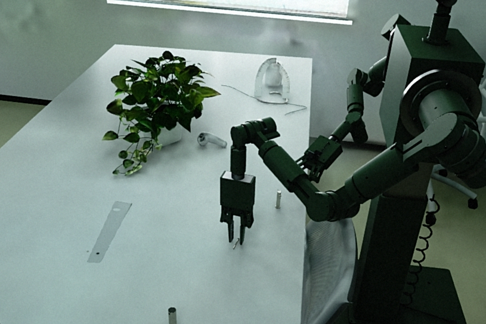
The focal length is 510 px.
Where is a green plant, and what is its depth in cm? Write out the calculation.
Pixel: (156, 127)
Edge pixels: (123, 69), (175, 141)
Apparent span = √((175 - 123)² + (141 - 69)²) = 89 px
Physical span ≈ 34.4 cm
Distance from the camera = focal length × physical span / apparent span = 510 × 34.4 / 89 = 197.1 cm
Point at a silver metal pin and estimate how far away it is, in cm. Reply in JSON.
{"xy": [172, 310], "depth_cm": 120.5}
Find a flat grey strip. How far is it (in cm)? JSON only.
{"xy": [99, 253], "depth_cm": 145.7}
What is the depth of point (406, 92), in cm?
122.5
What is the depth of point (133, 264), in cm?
143.0
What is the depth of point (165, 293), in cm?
134.1
